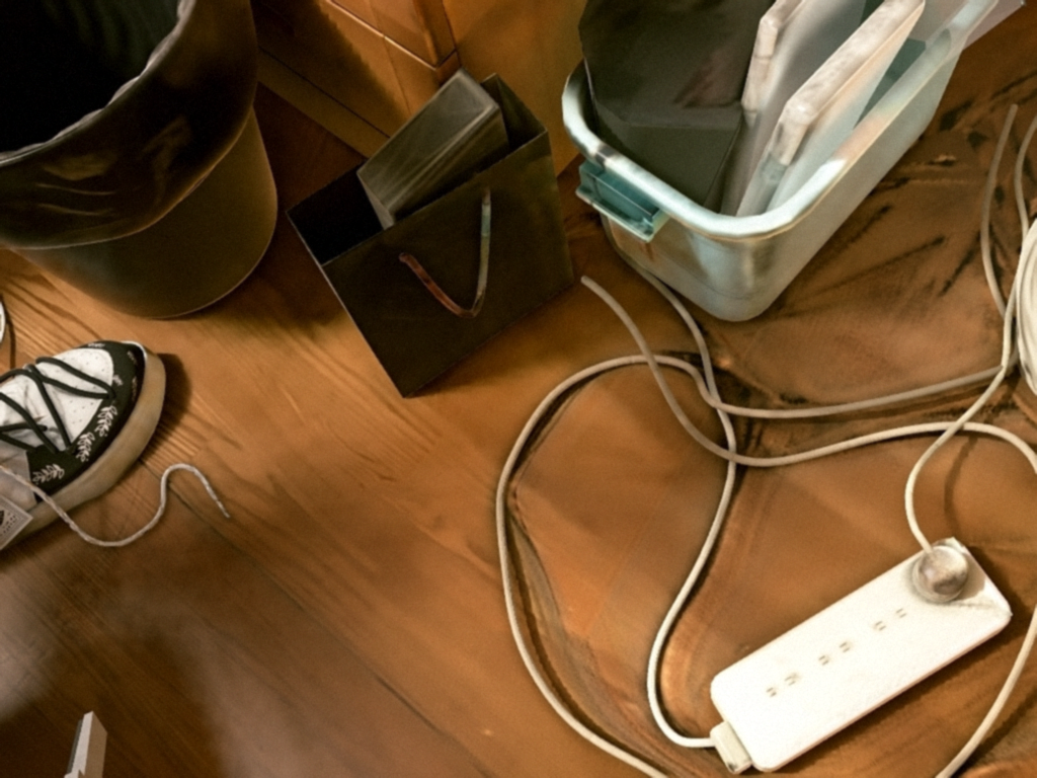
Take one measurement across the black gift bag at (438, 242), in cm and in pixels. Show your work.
Actual span ~ 16.7 cm
Edges: (343, 305), (553, 166)
Apparent span = sqrt((553 - 343)**2 + (305 - 166)**2) = 252 px
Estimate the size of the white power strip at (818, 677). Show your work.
Actual span ~ 21.1 cm
Edges: (714, 741), (987, 576)
Apparent span = sqrt((987 - 714)**2 + (741 - 576)**2) = 319 px
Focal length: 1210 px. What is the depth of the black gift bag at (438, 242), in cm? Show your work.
Depth = focal length * actual span / apparent span = 1210 * 16.7 / 252 = 80.2 cm
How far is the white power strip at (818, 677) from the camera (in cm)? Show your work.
Depth = focal length * actual span / apparent span = 1210 * 21.1 / 319 = 80.0 cm
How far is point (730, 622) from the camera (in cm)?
84.2
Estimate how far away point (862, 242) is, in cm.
94.3
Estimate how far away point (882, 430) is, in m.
0.881
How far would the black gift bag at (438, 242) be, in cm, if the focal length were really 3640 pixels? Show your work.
Depth = focal length * actual span / apparent span = 3640 * 16.7 / 252 = 241.2 cm
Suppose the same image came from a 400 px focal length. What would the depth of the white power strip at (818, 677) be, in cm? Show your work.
Depth = focal length * actual span / apparent span = 400 * 21.1 / 319 = 26.5 cm
